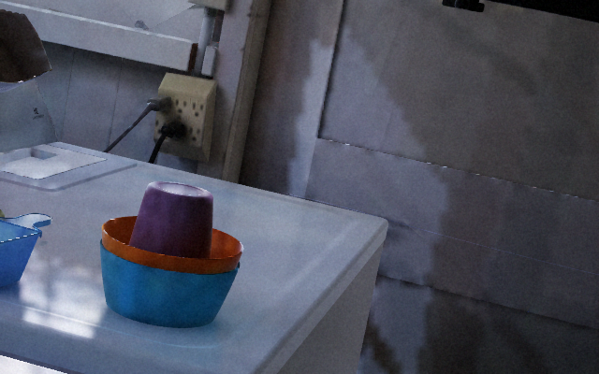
Input: The blue bowl at (148, 302) and the white rectangular lid at (18, 160): which is further from the camera?
Output: the white rectangular lid
Input: What's the distance from my viewpoint to the orange bowl at (224, 252)? A rough figure will do.
Output: 92 centimeters
Input: So how far away from us is pixel (444, 179) in this picture? A rough figure will do.
Output: 166 centimeters
